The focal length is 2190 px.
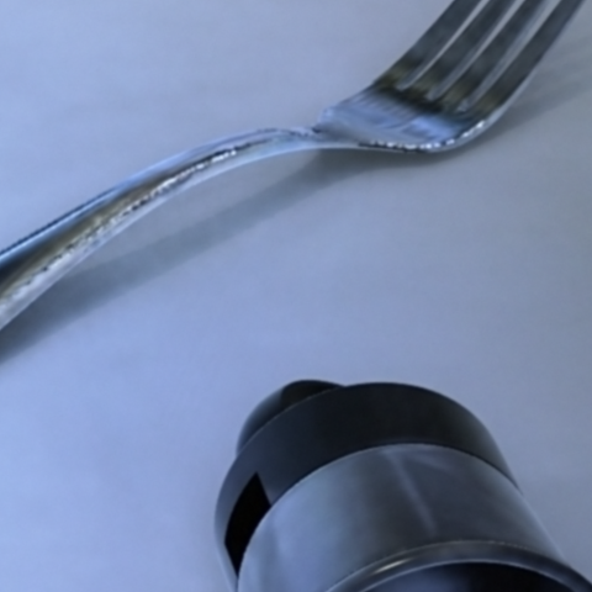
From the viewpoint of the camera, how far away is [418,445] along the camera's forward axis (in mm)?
237

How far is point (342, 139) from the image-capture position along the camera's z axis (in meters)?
0.372

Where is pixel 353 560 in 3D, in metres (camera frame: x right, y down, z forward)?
(0.006, 0.026, 0.218)

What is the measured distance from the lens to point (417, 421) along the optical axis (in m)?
0.242

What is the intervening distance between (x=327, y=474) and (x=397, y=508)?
1.3 cm

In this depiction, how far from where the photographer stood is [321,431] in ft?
0.793

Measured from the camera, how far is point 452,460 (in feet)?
0.770

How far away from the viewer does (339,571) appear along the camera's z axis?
0.714ft

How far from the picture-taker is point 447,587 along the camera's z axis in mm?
245

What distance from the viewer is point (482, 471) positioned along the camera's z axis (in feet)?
0.772

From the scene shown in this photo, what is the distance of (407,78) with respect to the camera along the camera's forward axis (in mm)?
400

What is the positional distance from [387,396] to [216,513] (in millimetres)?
24

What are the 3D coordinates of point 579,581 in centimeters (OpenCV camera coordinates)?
(2.8, 2.8, 21.7)

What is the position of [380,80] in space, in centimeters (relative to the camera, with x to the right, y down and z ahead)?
(1.5, -3.9, 40.1)
